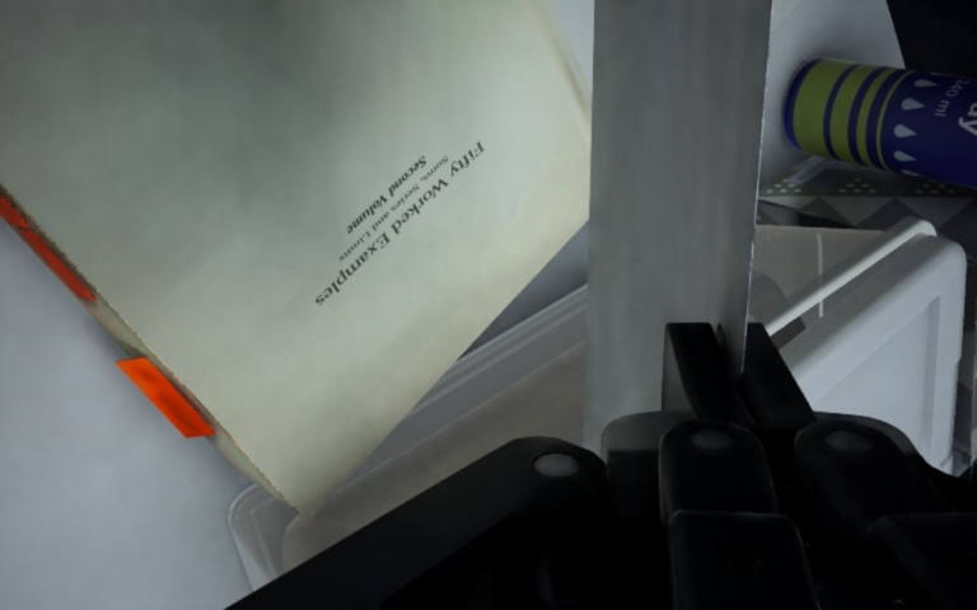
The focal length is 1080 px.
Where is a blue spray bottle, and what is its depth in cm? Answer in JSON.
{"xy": [872, 127], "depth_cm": 53.3}
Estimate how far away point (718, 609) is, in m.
0.088
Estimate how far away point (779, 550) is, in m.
0.095
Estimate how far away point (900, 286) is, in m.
0.441
